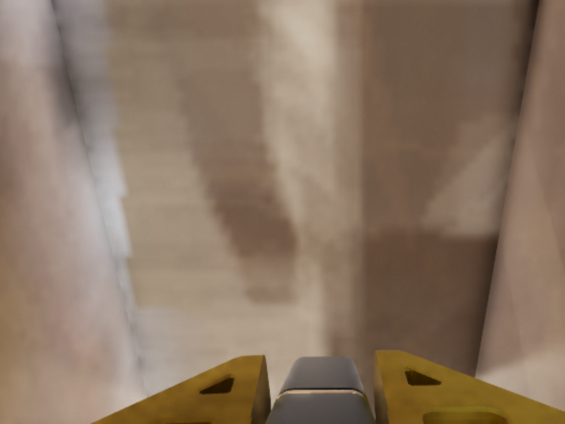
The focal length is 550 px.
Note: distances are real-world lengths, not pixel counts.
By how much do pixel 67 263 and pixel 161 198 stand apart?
0.027 metres

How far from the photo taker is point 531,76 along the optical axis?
0.381 feet

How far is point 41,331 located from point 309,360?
0.055m

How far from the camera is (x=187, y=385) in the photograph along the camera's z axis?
81 mm

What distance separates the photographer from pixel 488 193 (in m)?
0.134

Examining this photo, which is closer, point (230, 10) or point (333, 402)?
point (333, 402)

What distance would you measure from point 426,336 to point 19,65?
4.87 inches

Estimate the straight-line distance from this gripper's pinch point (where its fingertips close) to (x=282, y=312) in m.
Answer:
0.060

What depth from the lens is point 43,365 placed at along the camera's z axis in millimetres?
112

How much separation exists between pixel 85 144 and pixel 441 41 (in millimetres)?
84

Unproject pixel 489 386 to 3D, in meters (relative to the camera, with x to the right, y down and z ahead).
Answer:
(0.029, 0.024, 0.075)

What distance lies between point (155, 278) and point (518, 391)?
97mm

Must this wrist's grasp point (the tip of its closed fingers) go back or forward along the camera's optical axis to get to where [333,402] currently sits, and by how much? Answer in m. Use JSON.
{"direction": "back", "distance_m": 0.021}

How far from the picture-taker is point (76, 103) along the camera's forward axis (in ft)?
0.410

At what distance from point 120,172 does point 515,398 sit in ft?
0.328

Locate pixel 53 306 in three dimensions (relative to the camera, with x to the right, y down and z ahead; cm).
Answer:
(-4.8, 2.0, 11.6)

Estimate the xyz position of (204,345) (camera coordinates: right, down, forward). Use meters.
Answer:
(-0.023, 0.040, 0.162)

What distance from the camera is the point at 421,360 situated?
85mm

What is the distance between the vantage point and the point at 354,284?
0.149 m

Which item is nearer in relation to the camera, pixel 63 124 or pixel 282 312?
pixel 63 124

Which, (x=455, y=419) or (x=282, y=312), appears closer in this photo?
(x=455, y=419)

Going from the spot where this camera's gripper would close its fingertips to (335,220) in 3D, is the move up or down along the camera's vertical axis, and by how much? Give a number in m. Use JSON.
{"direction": "up", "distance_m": 0.025}

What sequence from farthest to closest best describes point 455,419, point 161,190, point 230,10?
point 161,190 > point 230,10 > point 455,419

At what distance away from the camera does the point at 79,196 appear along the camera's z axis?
12.7 cm

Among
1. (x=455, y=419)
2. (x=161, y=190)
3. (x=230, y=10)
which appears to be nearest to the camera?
(x=455, y=419)

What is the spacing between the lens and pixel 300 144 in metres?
0.129

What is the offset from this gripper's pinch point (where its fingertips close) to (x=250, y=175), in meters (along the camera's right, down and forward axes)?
(-0.014, -0.036, 0.038)
